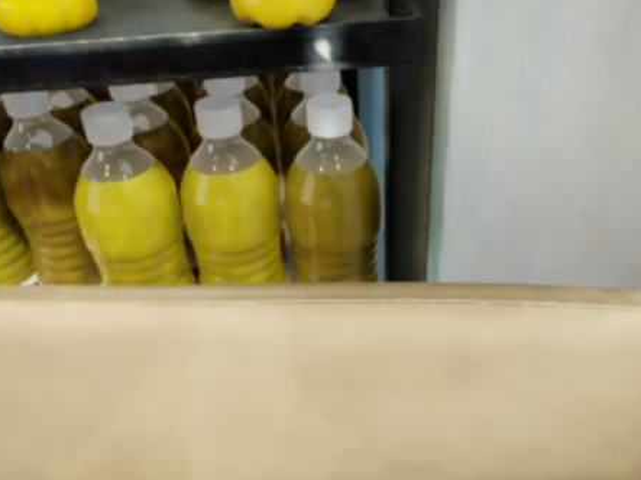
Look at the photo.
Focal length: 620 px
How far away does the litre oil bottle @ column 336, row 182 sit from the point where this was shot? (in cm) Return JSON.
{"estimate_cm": 45.0}
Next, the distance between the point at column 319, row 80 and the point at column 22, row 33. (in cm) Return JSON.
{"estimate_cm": 22.1}
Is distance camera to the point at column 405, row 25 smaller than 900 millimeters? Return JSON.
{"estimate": true}
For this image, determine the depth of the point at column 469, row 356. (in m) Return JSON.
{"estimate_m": 0.155}
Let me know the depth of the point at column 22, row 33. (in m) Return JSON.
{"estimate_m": 0.369}
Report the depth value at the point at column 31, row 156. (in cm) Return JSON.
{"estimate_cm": 50.6}
